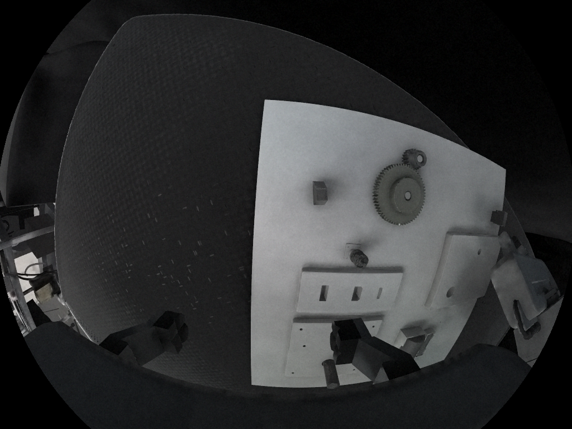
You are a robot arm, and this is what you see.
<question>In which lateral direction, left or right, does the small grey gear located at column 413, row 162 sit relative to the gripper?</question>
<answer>Right</answer>
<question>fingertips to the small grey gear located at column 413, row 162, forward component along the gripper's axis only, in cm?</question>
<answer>Around 8.8cm</answer>
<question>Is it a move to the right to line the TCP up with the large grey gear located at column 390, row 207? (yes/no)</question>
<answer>Yes</answer>
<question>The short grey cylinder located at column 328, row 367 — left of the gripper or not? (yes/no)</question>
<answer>No</answer>
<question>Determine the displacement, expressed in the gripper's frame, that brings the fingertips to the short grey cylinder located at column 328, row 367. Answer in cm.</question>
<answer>Right: 7.0cm, down: 14.8cm, forward: 8.5cm</answer>
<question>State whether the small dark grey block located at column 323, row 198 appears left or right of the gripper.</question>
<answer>Right</answer>
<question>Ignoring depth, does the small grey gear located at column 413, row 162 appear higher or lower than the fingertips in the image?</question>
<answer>Higher</answer>
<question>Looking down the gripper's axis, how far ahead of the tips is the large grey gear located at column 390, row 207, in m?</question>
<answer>Around 0.094m</answer>
